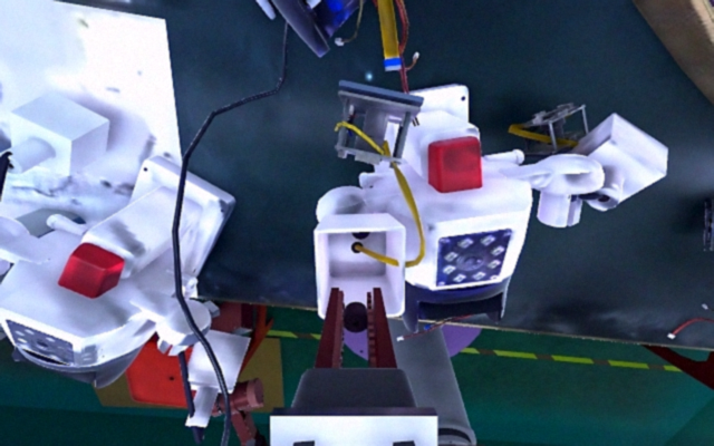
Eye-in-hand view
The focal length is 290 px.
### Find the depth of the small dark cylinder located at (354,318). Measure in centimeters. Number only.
13.9

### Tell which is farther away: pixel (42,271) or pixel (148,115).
pixel (148,115)

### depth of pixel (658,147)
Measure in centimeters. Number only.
23.1

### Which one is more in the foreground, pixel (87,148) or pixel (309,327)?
pixel (87,148)

